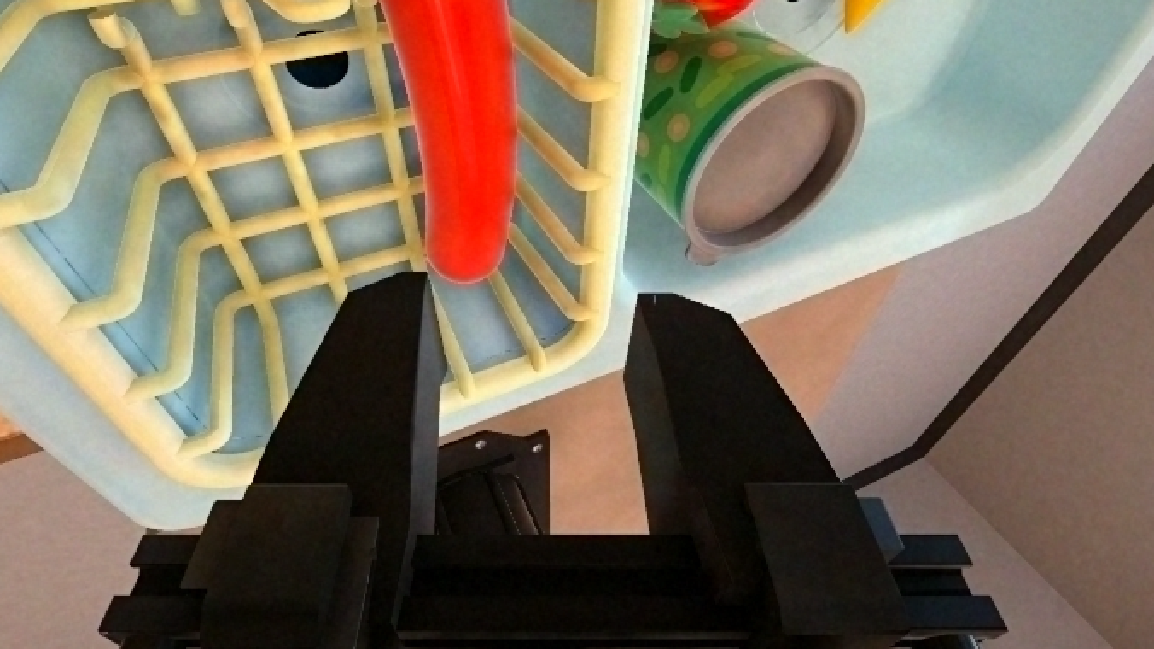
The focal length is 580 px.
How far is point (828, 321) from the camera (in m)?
0.513
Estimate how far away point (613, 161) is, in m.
0.139
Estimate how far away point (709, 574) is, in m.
0.065
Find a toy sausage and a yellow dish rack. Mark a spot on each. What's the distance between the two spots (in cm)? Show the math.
Toy sausage: pixel (473, 64), depth ≈ 12.5 cm
Yellow dish rack: pixel (74, 323), depth ≈ 11.1 cm
Gap in the image plane ≈ 9.3 cm
Depth gap = 12.5 - 11.1 = 1.4 cm
Straight-line distance = √(gap in the image plane² + depth gap²) = √(9.3² + 1.4²) = 9.4 cm
